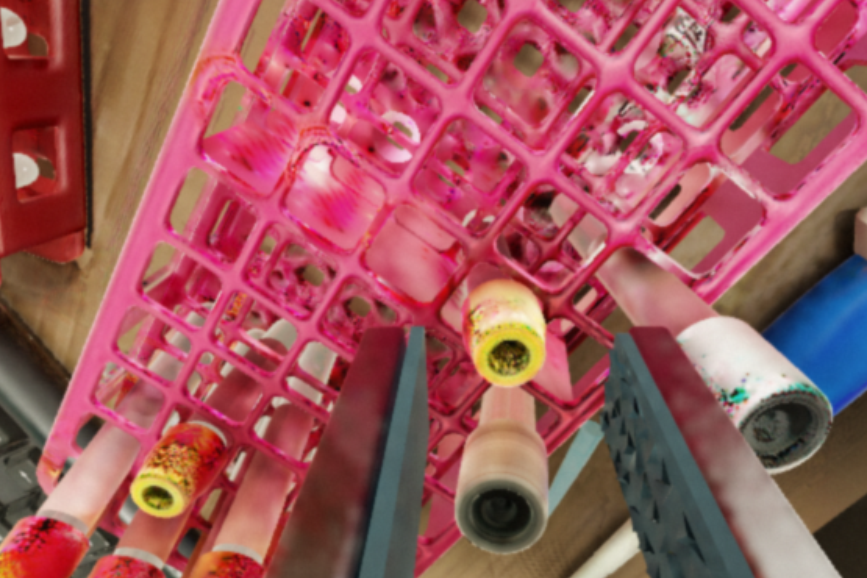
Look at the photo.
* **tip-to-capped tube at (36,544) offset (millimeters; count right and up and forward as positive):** (-105, -54, +13)
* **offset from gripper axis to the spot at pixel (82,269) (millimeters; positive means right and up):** (-156, -32)
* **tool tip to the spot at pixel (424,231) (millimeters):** 76
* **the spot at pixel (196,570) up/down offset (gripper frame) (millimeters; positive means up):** -60
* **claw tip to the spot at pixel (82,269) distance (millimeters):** 200
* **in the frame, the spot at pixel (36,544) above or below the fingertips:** below
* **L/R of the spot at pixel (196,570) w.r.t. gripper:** left
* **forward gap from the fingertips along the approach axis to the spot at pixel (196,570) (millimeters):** 11
